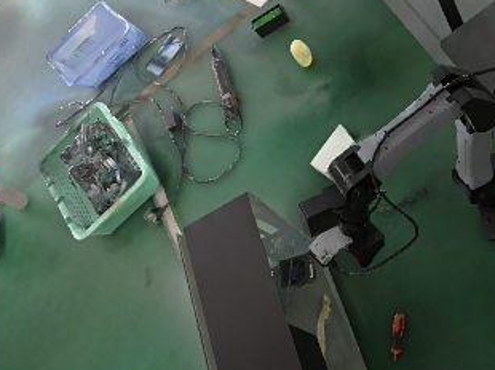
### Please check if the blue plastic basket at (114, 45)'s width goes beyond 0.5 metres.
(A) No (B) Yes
A

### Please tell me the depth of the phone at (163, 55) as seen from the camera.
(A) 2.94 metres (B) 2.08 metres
B

